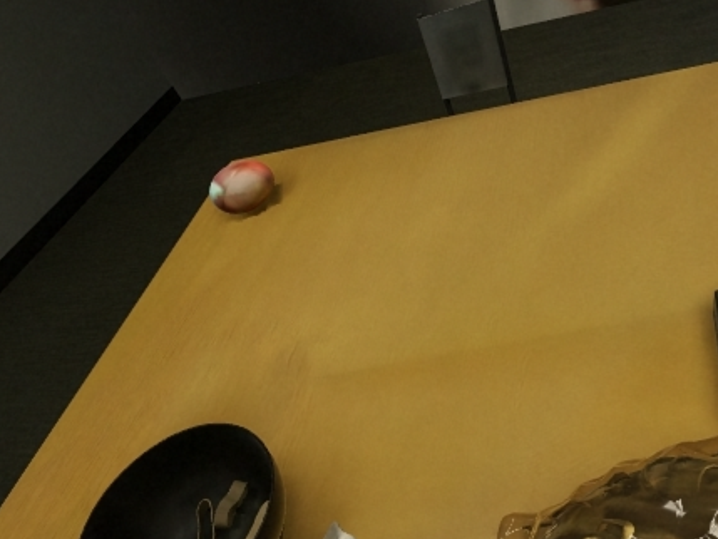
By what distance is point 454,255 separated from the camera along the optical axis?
69.7cm

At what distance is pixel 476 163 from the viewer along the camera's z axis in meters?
0.83

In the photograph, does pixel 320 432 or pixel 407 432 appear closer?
pixel 407 432

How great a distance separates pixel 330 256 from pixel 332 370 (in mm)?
201

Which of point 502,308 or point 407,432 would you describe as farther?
point 502,308

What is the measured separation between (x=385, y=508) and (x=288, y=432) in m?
0.15

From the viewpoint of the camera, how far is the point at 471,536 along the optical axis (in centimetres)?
43.1

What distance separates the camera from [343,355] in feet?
2.12

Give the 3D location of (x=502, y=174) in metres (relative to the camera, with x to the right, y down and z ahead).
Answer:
(0.192, -0.124, 0.781)

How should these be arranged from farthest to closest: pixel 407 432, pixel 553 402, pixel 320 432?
pixel 320 432, pixel 407 432, pixel 553 402

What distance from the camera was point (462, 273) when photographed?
666 mm

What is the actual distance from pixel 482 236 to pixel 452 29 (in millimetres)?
539

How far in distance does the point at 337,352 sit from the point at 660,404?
1.118ft

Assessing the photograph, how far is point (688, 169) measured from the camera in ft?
2.11

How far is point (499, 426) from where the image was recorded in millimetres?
495

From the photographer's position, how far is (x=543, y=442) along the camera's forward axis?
0.46 m

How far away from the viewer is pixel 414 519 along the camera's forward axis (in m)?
0.46

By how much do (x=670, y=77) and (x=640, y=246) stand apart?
35.2cm

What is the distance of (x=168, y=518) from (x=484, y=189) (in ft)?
1.70

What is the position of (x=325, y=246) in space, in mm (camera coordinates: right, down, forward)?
(-39, -27, 817)

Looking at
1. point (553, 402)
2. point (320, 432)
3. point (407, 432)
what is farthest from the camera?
point (320, 432)

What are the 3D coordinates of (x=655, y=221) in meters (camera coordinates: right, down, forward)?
(0.318, -0.053, 0.603)
